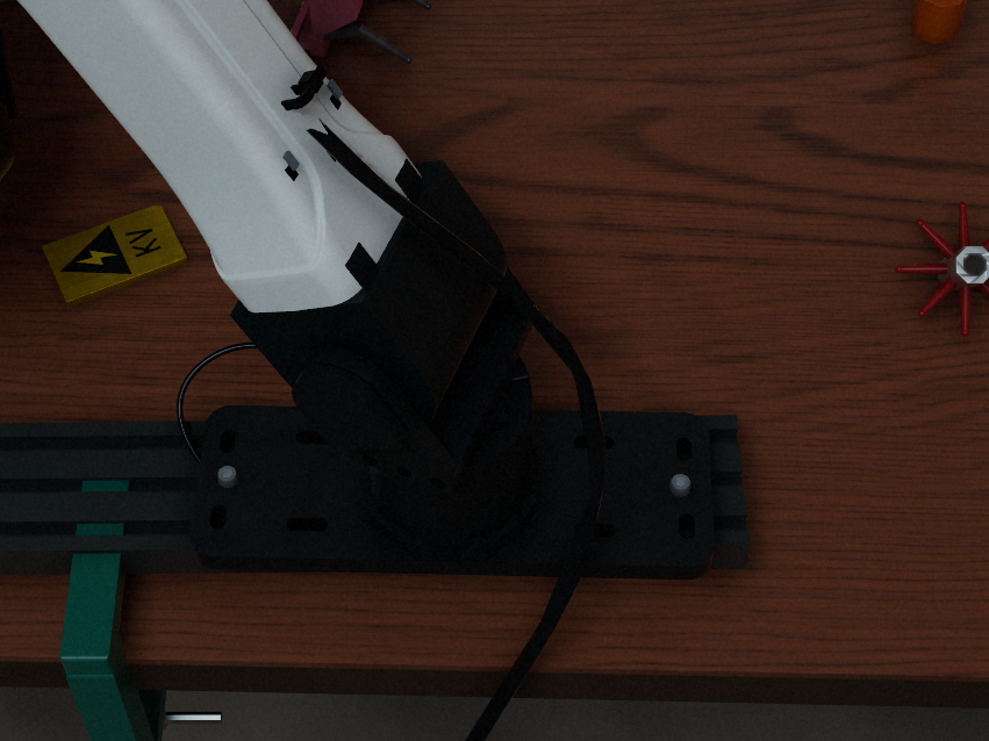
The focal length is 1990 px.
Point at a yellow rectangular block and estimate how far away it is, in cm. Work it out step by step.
Location: (117, 260)
Edge pixels: (54, 277), (175, 232)
Apparent size = sqrt((175 - 54)^2 + (277 - 232)^2) = 129 px
True size ≈ 5.8 cm
Depth = focal length * true size / apparent size = 1990 * 5.8 / 129 = 89.5 cm
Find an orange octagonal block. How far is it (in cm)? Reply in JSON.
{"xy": [945, 14], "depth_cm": 94.9}
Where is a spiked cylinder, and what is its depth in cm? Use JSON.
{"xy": [959, 263], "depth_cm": 84.1}
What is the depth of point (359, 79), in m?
0.971
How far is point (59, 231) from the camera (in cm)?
92.2
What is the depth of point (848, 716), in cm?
154.9
